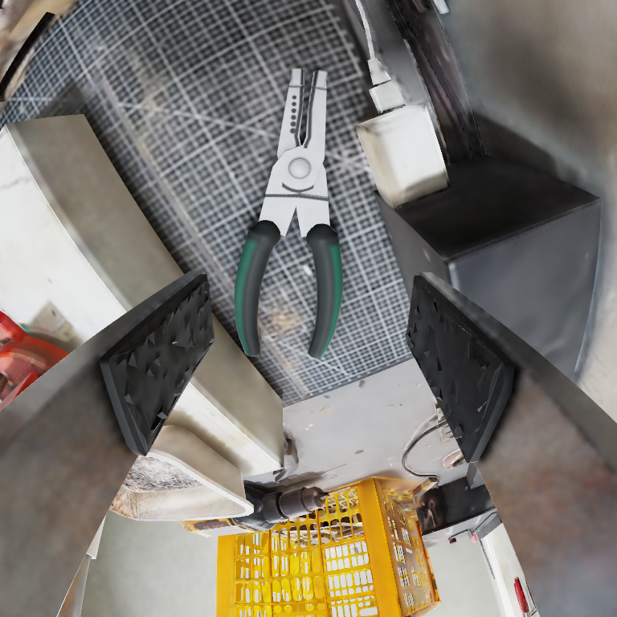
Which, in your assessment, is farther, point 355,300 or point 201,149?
point 355,300

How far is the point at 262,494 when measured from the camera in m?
0.40

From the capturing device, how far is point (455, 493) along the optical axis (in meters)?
0.46

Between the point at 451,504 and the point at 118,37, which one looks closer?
the point at 118,37

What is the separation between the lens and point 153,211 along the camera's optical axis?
18.5cm

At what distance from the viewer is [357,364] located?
275mm

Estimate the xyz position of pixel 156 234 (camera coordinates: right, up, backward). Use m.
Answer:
(-0.105, 0.051, -0.193)

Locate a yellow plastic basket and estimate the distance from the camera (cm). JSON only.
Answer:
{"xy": [387, 585], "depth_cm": 27.8}

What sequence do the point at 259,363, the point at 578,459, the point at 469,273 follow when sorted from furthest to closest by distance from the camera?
1. the point at 259,363
2. the point at 469,273
3. the point at 578,459

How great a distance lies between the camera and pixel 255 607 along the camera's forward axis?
37.9 centimetres

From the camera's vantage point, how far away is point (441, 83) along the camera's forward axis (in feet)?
0.47

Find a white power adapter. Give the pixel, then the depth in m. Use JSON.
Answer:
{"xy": [422, 173], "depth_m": 0.134}

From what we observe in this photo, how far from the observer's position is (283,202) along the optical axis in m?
0.18

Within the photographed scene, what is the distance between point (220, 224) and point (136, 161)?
0.07 meters

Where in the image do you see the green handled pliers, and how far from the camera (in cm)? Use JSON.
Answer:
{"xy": [285, 187], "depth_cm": 17.4}

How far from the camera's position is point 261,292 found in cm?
22.7

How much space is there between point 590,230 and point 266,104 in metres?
0.18

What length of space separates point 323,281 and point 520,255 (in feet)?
0.42

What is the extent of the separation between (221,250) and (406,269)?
0.12 metres

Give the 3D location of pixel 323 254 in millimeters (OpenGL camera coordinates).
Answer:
(9, 34, -196)
